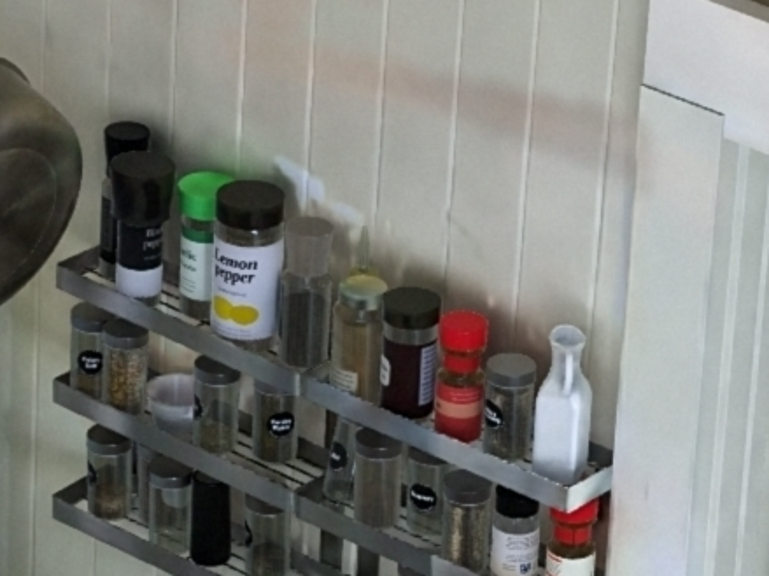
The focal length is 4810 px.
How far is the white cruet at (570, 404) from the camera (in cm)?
436.5
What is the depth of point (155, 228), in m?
4.508
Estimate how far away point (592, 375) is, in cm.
428.9
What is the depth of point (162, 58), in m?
4.517
